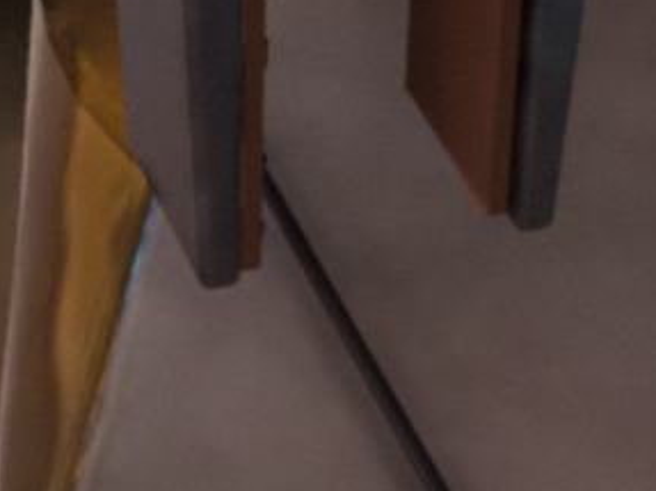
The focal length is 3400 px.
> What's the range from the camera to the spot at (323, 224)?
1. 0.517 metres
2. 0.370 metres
2.
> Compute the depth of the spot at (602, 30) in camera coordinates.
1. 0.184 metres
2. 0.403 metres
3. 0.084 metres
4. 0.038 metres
2.
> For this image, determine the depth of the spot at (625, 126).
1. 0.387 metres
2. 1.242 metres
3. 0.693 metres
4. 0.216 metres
1.
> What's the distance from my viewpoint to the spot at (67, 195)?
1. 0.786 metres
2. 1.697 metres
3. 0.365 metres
1.
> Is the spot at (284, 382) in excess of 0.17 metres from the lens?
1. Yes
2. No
1.
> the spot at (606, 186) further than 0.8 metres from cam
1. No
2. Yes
1.
